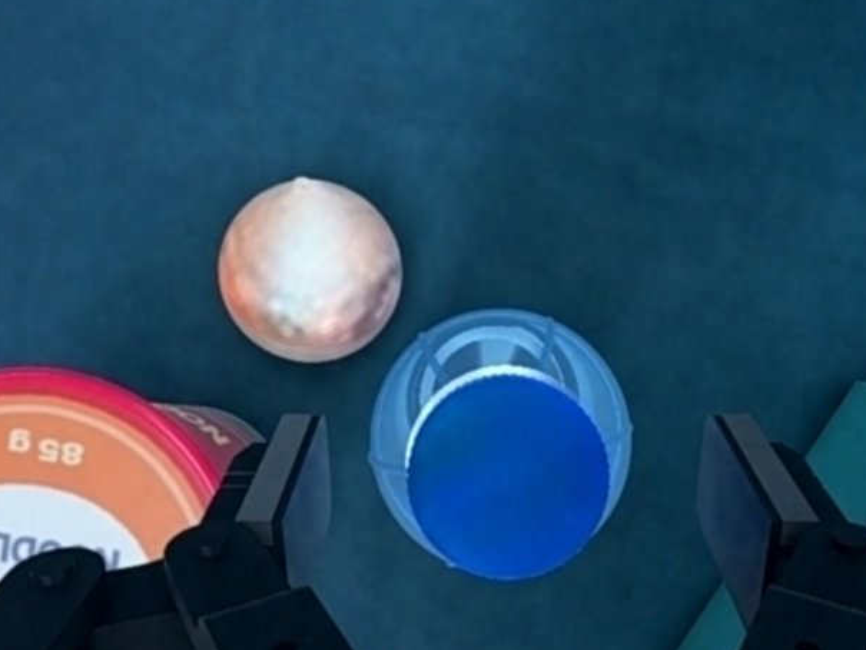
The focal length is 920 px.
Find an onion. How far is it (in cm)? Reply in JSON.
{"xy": [284, 246], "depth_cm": 29.3}
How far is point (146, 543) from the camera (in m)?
0.232
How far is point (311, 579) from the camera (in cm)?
14.9
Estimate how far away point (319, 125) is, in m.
0.354
